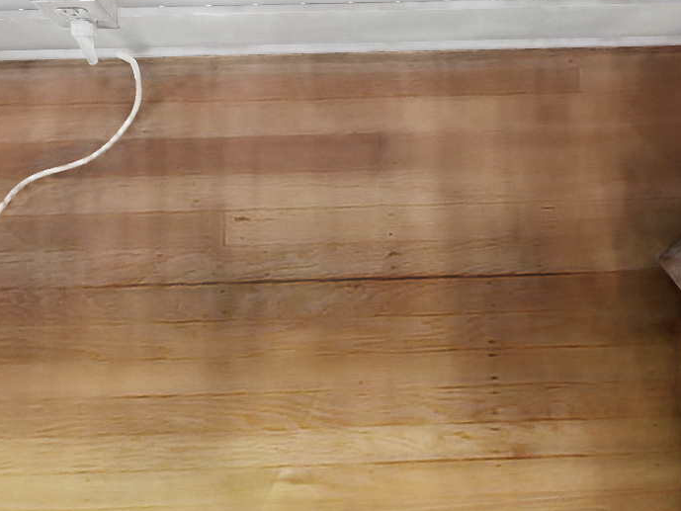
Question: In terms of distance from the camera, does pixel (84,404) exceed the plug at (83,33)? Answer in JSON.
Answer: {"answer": true}

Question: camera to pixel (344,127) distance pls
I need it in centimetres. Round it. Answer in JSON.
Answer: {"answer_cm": 122}

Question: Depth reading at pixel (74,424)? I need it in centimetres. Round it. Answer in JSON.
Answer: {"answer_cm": 120}

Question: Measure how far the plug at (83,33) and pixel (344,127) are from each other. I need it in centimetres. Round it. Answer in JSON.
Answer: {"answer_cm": 41}

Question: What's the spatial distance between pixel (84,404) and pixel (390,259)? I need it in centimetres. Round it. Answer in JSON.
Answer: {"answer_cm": 48}

